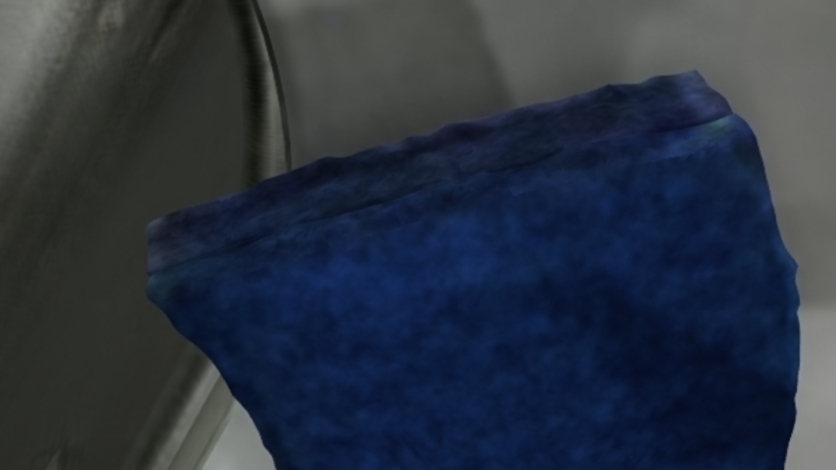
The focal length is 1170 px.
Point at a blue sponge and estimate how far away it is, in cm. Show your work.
Position in the image: (648, 317)
Edge pixels: (261, 438), (798, 308)
Apparent size = sqrt((798 - 261)^2 + (438 - 308)^2) = 553 px
Actual size ≈ 6.4 cm
Distance = focal length * actual size / apparent size = 1170 * 6.4 / 553 = 13.5 cm
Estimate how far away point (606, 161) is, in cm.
12.8
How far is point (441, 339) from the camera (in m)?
0.135
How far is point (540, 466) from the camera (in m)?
0.143
